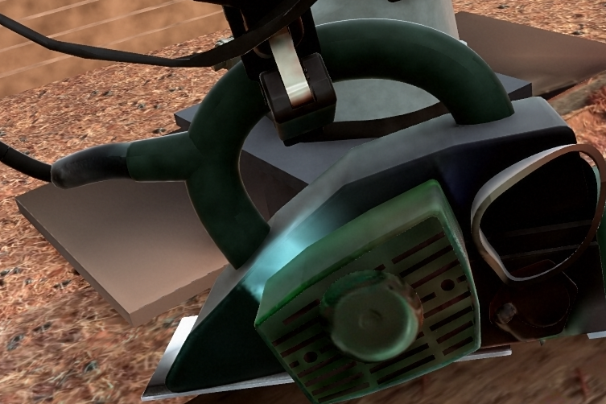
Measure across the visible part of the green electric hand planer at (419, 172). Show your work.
Actual span ≈ 16.7 cm
Endpoints: (389, 19), (456, 361)
Apparent span = √((456 − 389)² + (361 − 19)²) = 349 px
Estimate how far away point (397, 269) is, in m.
0.379
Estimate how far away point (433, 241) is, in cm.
37.4
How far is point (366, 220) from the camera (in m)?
0.410
